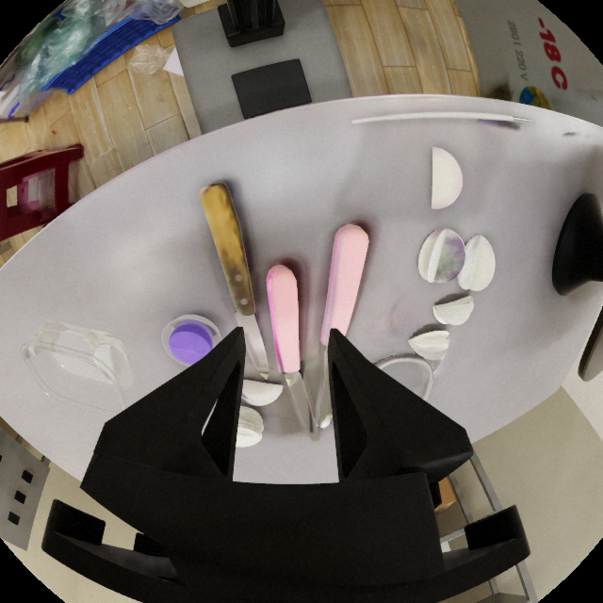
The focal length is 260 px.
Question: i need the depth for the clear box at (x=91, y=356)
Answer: Somewhere near 18.5 cm.

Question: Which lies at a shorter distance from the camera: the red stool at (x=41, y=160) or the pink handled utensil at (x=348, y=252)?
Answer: The pink handled utensil, it seems.

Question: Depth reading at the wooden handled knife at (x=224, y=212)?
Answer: About 16.7 cm.

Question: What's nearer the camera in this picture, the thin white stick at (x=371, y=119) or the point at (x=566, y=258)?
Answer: the thin white stick at (x=371, y=119)

